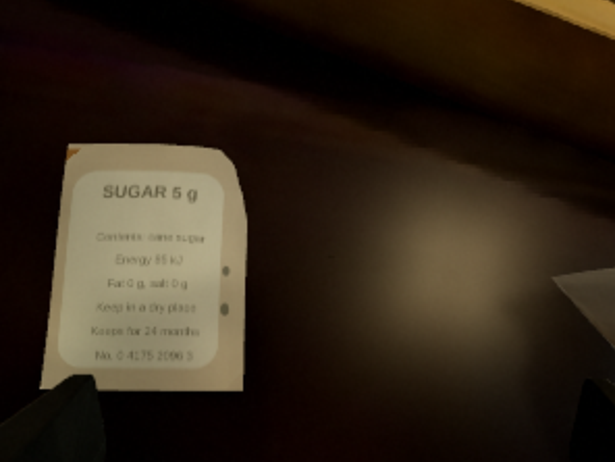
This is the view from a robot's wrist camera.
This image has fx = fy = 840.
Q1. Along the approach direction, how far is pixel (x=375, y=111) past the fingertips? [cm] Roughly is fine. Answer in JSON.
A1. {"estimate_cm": 13}

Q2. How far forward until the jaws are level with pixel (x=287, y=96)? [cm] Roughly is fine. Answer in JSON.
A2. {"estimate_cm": 13}

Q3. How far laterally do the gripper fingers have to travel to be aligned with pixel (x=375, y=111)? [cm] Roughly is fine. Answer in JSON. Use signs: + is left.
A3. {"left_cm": -1}

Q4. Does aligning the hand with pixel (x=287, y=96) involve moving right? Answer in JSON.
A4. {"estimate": false}

